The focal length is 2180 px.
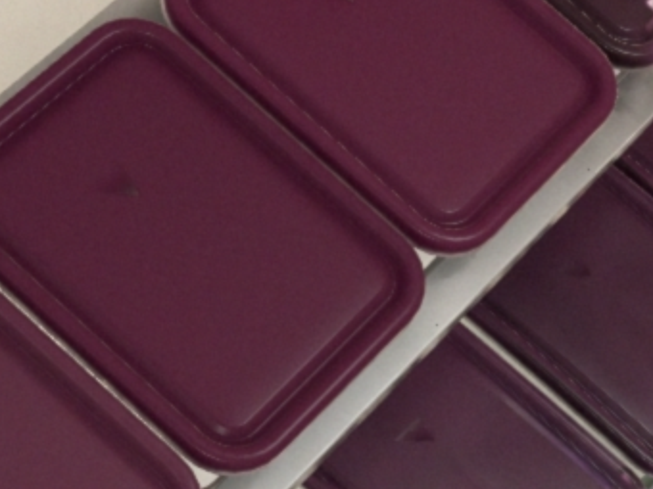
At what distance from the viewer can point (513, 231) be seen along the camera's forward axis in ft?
3.131

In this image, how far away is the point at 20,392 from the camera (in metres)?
0.837

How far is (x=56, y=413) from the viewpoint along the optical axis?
837 mm

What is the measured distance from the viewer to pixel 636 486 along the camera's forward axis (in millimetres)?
1154

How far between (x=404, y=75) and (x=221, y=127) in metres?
0.088

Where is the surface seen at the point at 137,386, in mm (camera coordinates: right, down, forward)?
(-74, 55, 847)

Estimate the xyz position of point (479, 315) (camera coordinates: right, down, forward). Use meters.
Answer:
(0.083, 0.039, 1.182)

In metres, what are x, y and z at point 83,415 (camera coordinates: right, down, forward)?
(-0.094, 0.066, 0.841)

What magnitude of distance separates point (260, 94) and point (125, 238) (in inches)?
3.62

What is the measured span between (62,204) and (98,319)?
0.052 meters

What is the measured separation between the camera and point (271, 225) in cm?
89.7

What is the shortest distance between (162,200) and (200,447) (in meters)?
0.110

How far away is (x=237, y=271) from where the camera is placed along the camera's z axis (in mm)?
884

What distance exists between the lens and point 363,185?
914mm

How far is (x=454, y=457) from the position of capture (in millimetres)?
1140

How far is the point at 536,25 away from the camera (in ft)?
3.211
